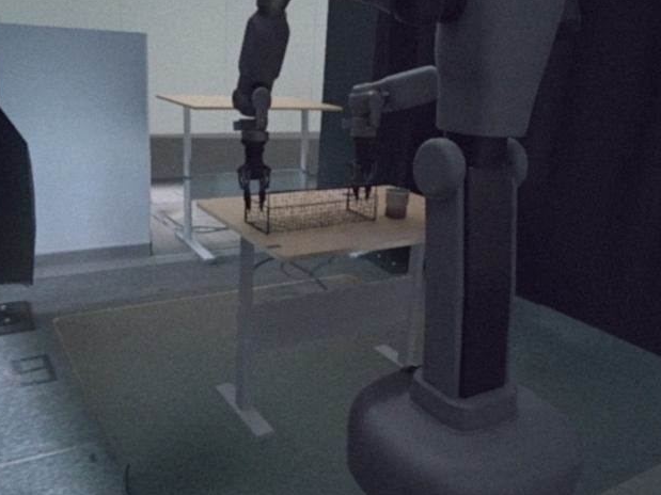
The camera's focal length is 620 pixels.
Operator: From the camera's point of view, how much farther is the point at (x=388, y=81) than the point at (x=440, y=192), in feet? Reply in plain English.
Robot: About 1.2 ft further away.
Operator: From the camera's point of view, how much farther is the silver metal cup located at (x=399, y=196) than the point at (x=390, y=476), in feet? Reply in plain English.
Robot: About 1.4 ft further away.
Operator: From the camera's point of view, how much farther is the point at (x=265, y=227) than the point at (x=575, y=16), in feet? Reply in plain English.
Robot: About 0.8 ft further away.
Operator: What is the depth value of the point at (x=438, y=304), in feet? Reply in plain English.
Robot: About 5.1 ft from the camera.
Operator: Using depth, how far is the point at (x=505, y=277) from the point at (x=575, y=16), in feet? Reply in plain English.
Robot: Around 2.1 ft.
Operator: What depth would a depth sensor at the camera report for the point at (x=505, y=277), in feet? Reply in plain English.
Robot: 5.1 ft, roughly.
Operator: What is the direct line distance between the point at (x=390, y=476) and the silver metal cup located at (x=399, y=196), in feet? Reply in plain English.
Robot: Approximately 2.7 ft.
